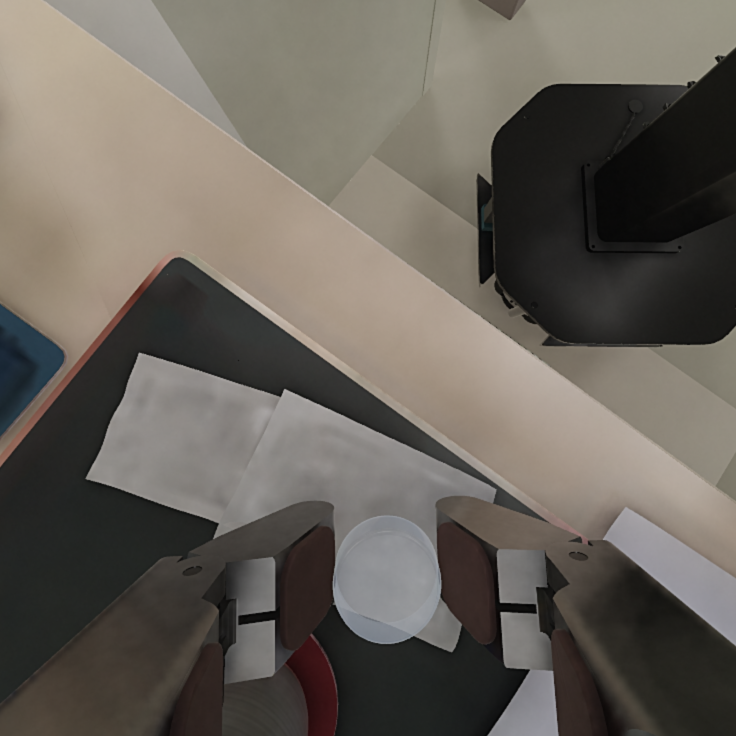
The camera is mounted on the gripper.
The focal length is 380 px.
The spot at pixel (x=169, y=498) — depth in centimeters? Round it. Leave out the unit.
Answer: 21
Say the depth of the spot at pixel (x=503, y=723). In centimeters, please. Round it. Leave out the unit.
Answer: 20
Note to self: check how much farther the spot at pixel (x=292, y=359) is from the camera than the spot at pixel (x=696, y=649). In centimeters, please. Round it. Leave out the unit.
Answer: 13
I'd like the distance from the camera to the spot at pixel (x=73, y=507). In centimeters, please. Round it. Leave out the unit.
Answer: 21
Identify whichever of the spot at pixel (x=458, y=584) and the spot at pixel (x=186, y=574) lies farther from the camera.
Answer: spot at pixel (x=458, y=584)
What's the spatial distance between the spot at pixel (x=696, y=649) and the spot at pixel (x=73, y=507) in centimeters? Round it. Leave out the unit.
Answer: 25
